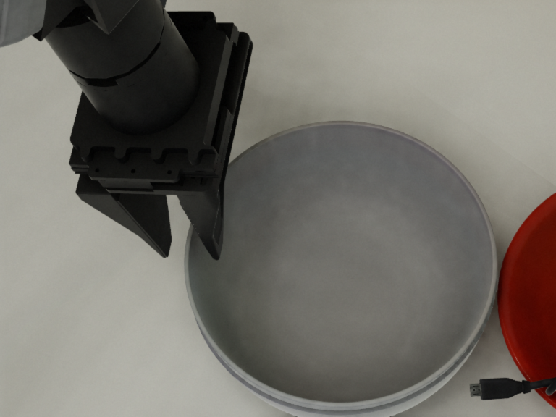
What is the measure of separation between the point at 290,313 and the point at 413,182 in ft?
0.337

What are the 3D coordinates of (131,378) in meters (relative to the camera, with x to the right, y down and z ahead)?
(-0.085, 0.099, 1.048)

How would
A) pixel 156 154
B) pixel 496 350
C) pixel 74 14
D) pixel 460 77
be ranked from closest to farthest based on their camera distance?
pixel 74 14 → pixel 156 154 → pixel 496 350 → pixel 460 77

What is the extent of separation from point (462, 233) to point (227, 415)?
169mm

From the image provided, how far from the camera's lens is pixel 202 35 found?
942 mm

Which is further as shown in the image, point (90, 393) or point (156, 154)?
point (90, 393)

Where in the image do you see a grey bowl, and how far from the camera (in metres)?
[354,287], 1.044 metres

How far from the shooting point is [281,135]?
3.341 feet

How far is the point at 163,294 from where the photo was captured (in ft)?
3.511

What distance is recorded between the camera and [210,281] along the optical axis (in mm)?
1023

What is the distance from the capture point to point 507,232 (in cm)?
106.6

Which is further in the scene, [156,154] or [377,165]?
[377,165]

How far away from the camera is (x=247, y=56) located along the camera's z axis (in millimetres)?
968

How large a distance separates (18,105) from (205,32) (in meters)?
0.233

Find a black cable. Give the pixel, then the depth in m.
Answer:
(505,391), 0.956 m

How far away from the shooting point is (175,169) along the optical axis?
91.5cm

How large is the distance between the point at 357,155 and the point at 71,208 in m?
0.185

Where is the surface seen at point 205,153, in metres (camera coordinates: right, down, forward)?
(-0.037, -0.028, 0.913)

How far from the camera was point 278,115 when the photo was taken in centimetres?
111.6
